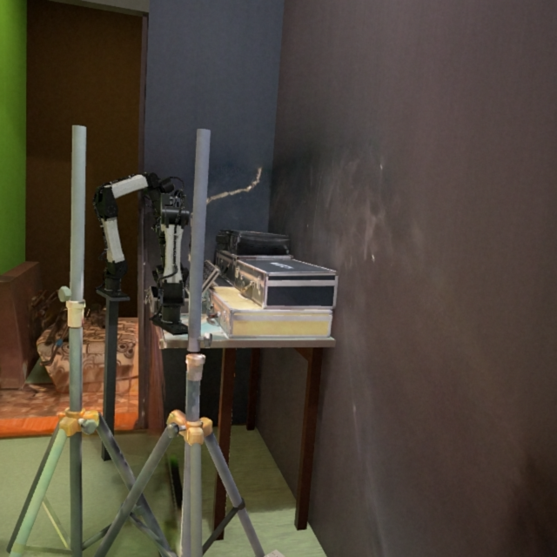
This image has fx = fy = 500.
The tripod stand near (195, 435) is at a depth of 1.4 meters.
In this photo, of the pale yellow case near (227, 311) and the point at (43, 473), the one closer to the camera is the point at (43, 473).
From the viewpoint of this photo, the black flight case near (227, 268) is 2.3 meters away.
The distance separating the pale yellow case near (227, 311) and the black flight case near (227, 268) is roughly 0.6 meters.
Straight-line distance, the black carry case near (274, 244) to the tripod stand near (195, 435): 1.0 meters.
